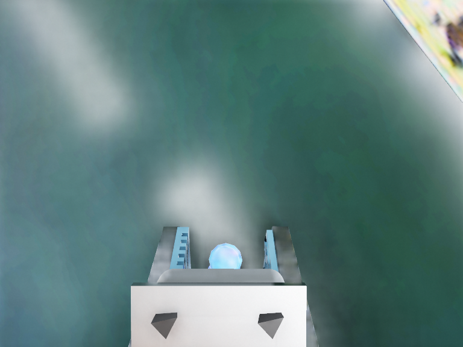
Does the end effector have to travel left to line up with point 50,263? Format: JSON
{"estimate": true}
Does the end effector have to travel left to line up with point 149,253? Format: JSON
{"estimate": true}
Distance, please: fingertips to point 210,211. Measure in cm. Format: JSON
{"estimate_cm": 2.4}
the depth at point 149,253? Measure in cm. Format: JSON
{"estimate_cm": 18.8}
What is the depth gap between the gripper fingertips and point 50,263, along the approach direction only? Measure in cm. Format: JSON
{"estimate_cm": 1.1}
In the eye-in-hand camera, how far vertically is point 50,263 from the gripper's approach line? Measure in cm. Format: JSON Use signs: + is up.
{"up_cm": -1.3}
